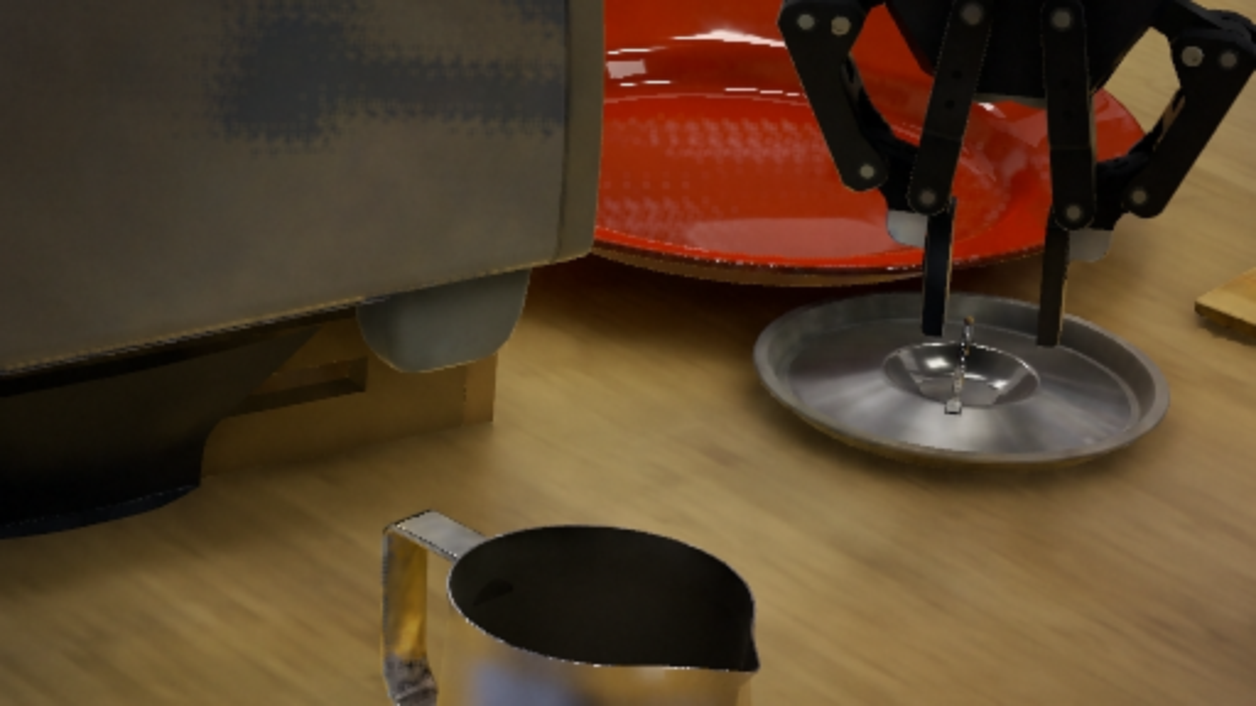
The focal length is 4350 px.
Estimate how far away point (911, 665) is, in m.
1.109
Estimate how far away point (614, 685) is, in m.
0.923
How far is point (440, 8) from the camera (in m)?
1.106
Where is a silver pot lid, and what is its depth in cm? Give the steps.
Position in the image: (1021, 425)
Opposite edges: (753, 360), (1169, 401)
Size in pixels = sqrt((1169 - 753)**2 + (401 - 360)**2) = 418 px
Actual size ~ 12.0 cm
Depth = focal length * actual size / size in pixels = 4350 * 12.0 / 418 = 124.9 cm
